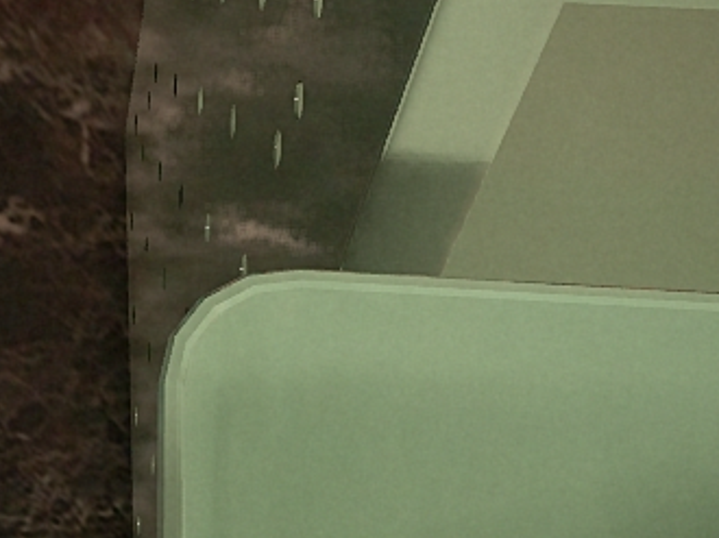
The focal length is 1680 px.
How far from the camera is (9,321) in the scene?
17.25 inches

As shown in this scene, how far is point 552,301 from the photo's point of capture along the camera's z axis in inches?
4.84

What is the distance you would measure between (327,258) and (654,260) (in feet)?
0.460

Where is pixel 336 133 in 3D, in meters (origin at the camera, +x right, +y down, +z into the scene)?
(-0.003, -0.016, 0.199)

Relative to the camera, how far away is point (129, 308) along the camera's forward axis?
44.3cm

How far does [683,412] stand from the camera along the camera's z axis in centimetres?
13.6

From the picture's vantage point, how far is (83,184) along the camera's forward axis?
467 millimetres

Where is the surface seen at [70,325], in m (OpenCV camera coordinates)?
(-0.076, 0.015, 0.441)

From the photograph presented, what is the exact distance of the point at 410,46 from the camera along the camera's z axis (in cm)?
16.8

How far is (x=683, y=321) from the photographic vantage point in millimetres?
126

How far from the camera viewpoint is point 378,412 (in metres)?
0.133

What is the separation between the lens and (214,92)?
300 mm

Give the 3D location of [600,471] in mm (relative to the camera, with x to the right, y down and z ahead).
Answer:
(20, 17, 142)
